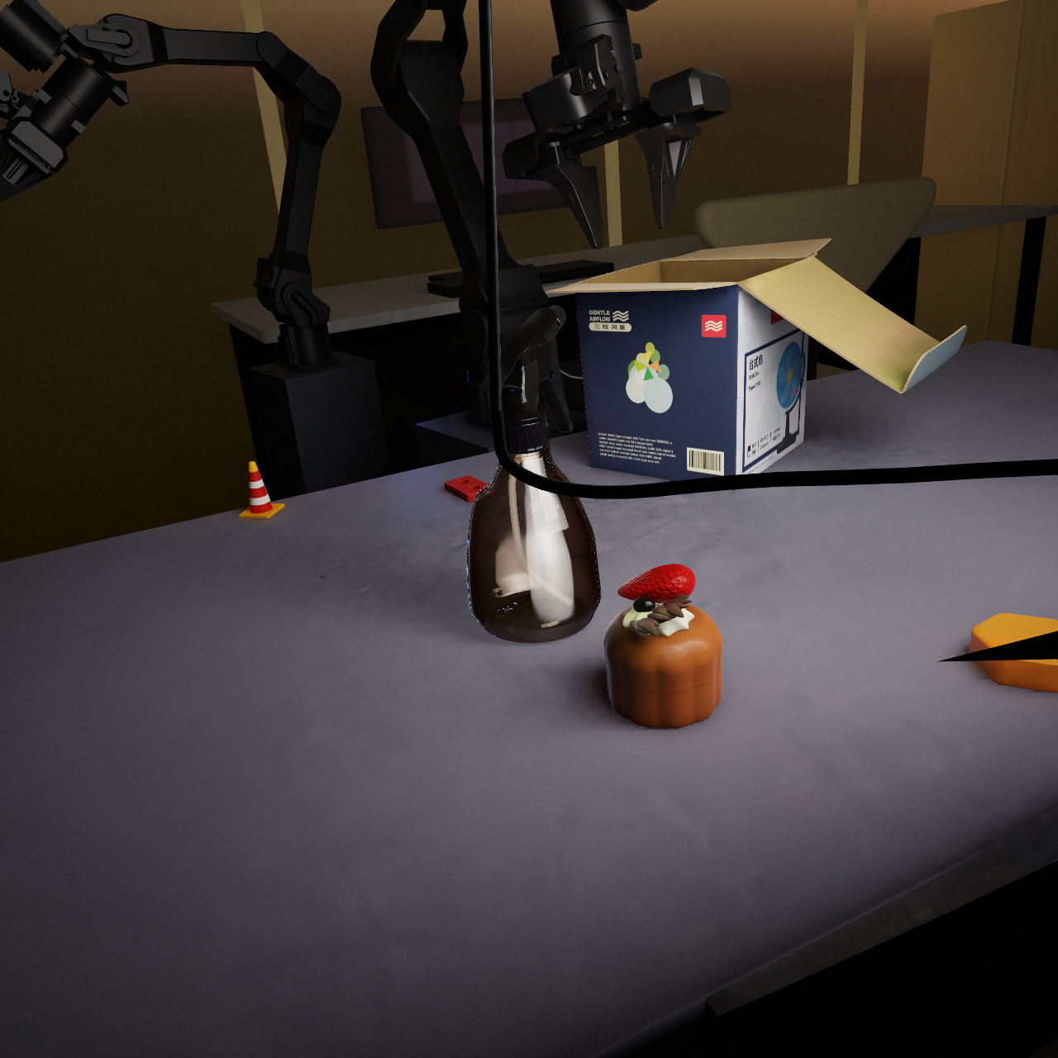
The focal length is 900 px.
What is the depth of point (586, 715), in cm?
44.0
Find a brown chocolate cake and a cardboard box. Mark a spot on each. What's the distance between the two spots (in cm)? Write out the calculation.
Brown chocolate cake: at (669, 645), depth ≈ 41.2 cm
Cardboard box: at (741, 350), depth ≈ 66.7 cm
Offset in the image plane ≈ 20.8 cm
Depth offset = 66.7 − 41.2 = 25.5 cm
Total distance = √(offset in the image plane² + depth offset²) = √(20.8² + 25.5²) = 32.9 cm
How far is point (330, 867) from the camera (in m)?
0.358
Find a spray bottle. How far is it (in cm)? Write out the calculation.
Location: (509, 569)
Opposite edges: (467, 550), (596, 550)
Apparent span = 596 − 467 = 129 px
Physical span ≈ 7.3 cm
Distance = focal length × physical span / apparent span = 900 × 7.3 / 129 = 50.9 cm
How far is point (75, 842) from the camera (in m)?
0.385
